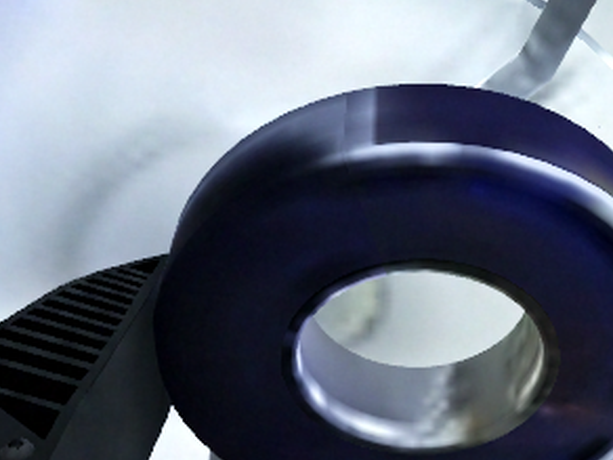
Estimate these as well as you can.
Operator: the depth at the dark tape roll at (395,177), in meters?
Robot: Depth: 0.143 m.
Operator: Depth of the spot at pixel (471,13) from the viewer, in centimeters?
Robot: Roughly 16.9 cm from the viewpoint.
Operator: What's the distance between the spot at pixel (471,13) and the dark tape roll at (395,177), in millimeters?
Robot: Around 42 mm.
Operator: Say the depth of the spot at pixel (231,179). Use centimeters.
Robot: It's roughly 15.3 cm from the lens.
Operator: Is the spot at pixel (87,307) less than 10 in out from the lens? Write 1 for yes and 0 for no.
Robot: 1
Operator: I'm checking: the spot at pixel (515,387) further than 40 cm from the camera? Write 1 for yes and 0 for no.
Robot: 0
